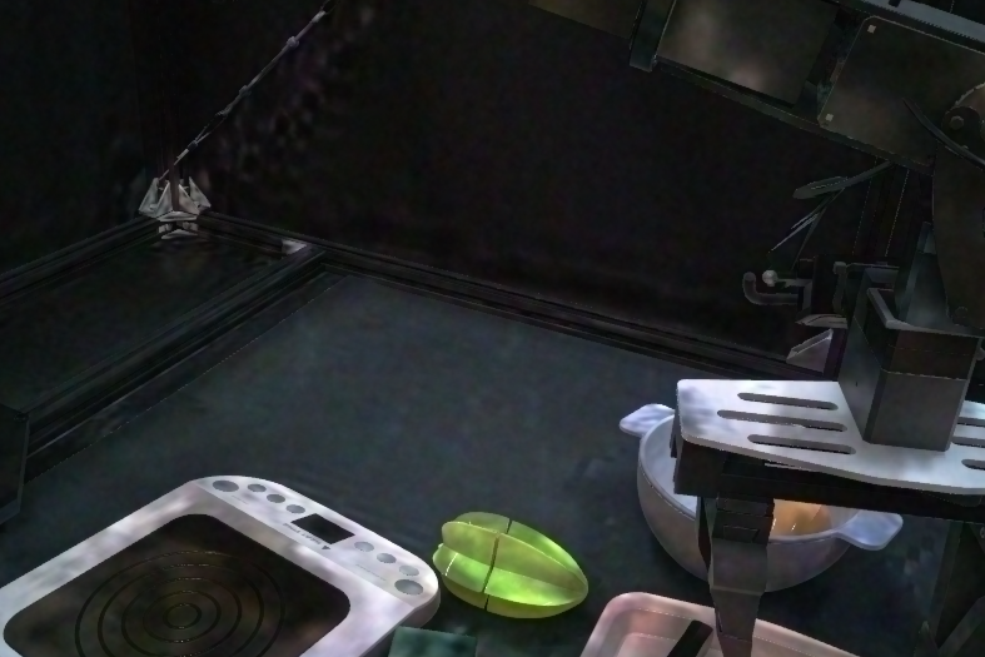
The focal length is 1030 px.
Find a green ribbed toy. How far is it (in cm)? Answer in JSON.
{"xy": [462, 576], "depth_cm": 50.2}
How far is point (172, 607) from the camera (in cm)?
45.9
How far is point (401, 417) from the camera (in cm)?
67.5
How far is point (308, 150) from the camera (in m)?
0.867
